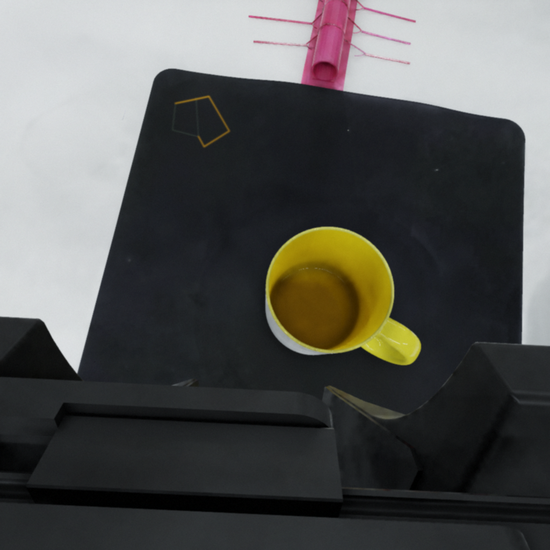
**Question:** What depth would a depth sensor at the camera report for the pink holder seen at x=329, y=14? Round it.
**Answer:** 37 cm

**Question:** Estimate how far the pink holder seen at x=329, y=14 lies from the spot at pixel x=145, y=248 in the physical scene. Round it.
**Answer:** 29 cm

**Question:** How far is the spot at pixel x=117, y=214 from where the picture was taken? Round it.
**Answer:** 35 cm

